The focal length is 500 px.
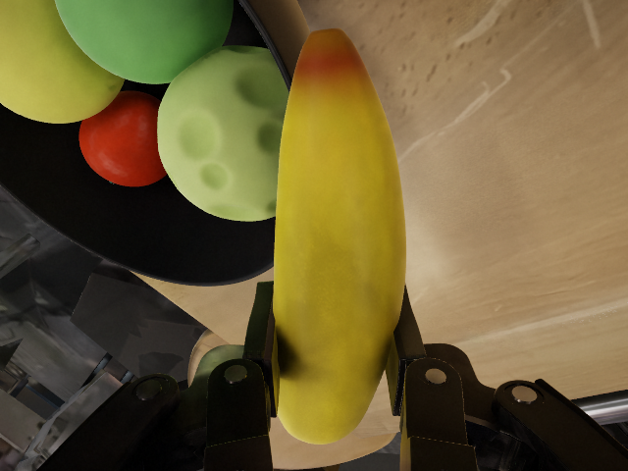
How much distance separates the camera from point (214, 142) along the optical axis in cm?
16.0

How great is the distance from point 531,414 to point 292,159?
7.6cm

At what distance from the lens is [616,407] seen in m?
0.326

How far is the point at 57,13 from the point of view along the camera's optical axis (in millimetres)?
179

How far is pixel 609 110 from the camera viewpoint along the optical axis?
7.06 inches

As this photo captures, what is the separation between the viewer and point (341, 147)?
0.108 m

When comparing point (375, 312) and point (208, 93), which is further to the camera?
point (208, 93)

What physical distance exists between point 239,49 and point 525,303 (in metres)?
0.189

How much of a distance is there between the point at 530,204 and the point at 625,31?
77 millimetres

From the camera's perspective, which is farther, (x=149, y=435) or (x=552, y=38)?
(x=552, y=38)

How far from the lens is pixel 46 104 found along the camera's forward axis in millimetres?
191

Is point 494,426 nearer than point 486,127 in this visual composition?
Yes

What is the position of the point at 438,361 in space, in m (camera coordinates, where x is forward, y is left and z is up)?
(0.121, -0.030, -0.031)

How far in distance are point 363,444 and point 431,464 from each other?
68.3cm

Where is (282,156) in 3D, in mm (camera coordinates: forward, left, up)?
(116, 7, 19)

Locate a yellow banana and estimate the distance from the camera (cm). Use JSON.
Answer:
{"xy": [326, 329], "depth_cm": 12.4}

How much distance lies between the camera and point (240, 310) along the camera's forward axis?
0.361 meters

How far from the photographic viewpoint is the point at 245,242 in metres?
0.230
